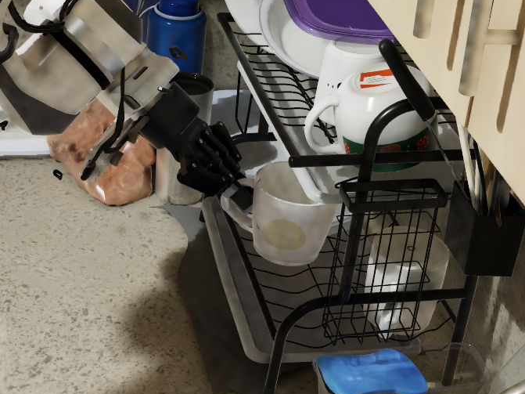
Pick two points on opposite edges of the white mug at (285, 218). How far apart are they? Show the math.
Real size ~ 13.2 cm
Edge pixels: (239, 179), (320, 248)
Size in pixels = sqrt((320 - 239)**2 + (248 - 179)**2) = 106 px
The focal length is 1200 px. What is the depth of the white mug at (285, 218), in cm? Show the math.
Distance = focal length * real size / size in pixels = 1200 * 13.2 / 106 = 149.4 cm
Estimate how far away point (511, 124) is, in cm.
76.8
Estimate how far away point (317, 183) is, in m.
1.39
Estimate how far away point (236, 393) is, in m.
1.47
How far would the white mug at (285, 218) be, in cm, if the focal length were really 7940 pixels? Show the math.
Distance = focal length * real size / size in pixels = 7940 * 13.2 / 106 = 988.8 cm
